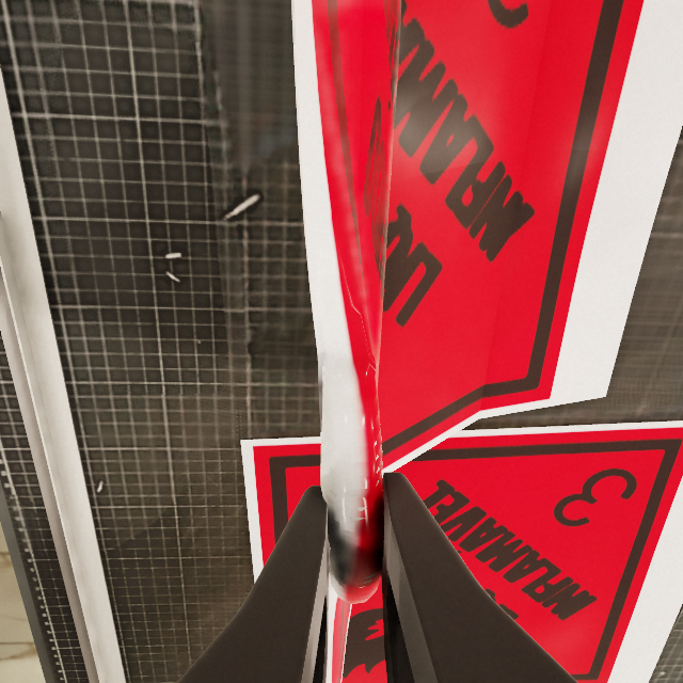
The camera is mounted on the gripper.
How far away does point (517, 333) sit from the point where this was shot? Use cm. Approximately 35.8 centimeters.
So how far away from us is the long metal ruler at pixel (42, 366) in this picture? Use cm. Approximately 36.3 centimeters.
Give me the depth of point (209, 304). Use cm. Approximately 35.3 centimeters.
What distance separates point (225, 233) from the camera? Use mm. Approximately 333 millimeters.
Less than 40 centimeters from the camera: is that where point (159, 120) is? Yes.
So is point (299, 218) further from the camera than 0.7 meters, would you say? No.
